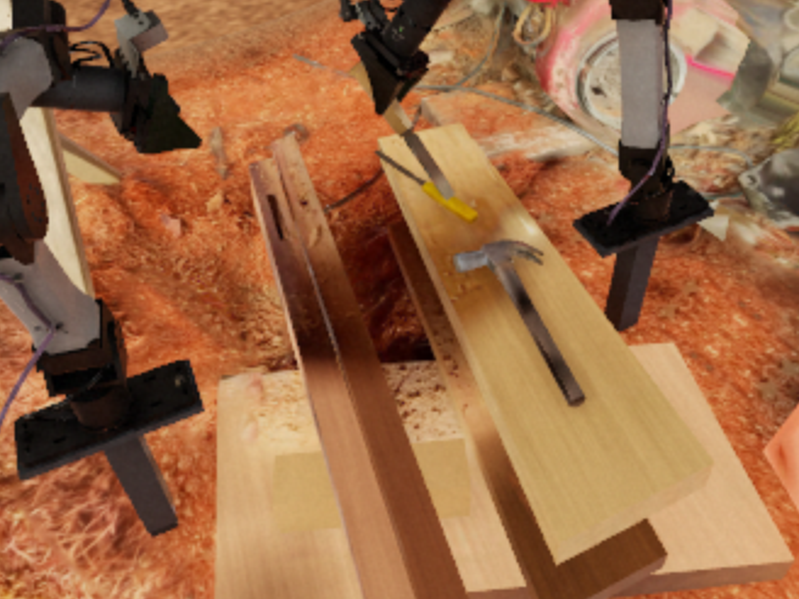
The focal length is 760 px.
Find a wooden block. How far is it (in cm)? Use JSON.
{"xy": [520, 137], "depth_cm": 165.8}
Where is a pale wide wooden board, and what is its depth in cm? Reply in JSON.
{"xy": [588, 493], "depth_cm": 85.3}
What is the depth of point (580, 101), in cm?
156.8
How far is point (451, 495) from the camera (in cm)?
98.5
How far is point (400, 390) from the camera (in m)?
1.177
